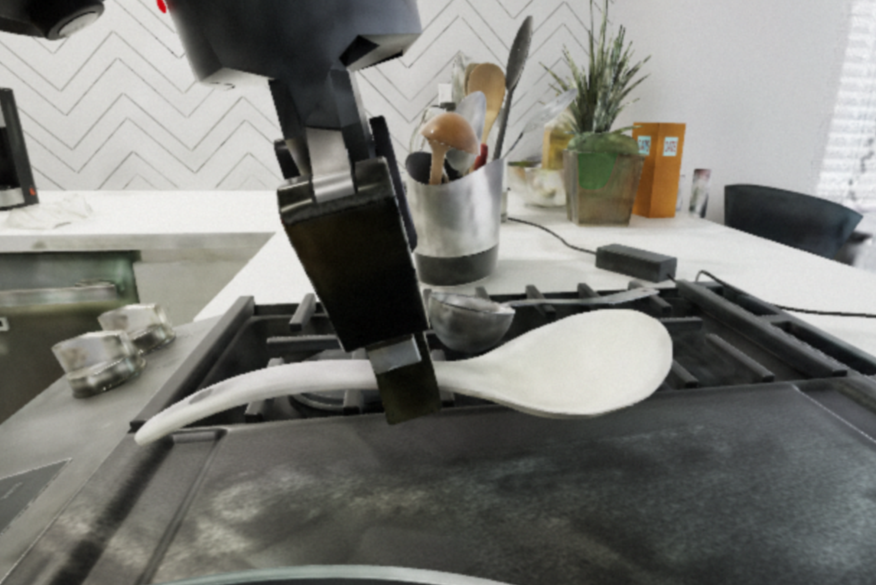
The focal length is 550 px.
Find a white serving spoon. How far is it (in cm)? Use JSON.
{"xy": [570, 354], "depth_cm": 25.6}
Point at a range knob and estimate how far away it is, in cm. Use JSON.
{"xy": [91, 371], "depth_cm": 43.2}
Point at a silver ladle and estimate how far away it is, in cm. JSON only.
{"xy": [469, 314], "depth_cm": 40.3}
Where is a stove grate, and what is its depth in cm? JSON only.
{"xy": [178, 386], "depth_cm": 37.1}
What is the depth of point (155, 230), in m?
1.027
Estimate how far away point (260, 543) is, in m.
0.243
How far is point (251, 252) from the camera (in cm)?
107.7
